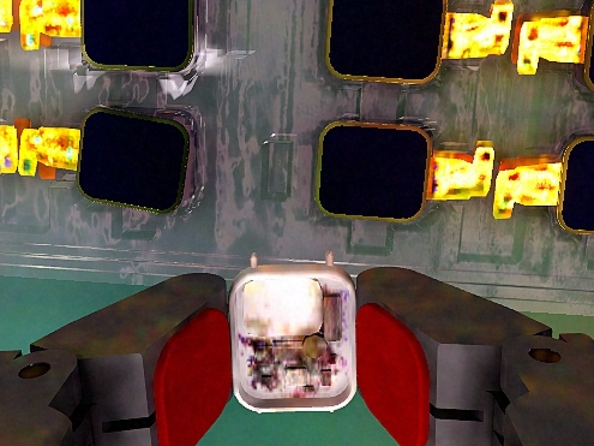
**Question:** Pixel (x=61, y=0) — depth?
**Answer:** Estimated at 18.4 centimeters.

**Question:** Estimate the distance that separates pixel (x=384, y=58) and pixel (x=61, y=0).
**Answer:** Looks like 11.4 centimeters.

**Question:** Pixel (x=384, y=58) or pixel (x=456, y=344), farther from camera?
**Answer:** My answer is pixel (x=384, y=58).

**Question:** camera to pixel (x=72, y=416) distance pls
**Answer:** I'd estimate 11.7 centimeters.

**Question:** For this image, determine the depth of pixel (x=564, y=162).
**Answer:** Close to 18.9 centimeters.

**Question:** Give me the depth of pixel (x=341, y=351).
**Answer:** 16.6 centimeters, roughly.

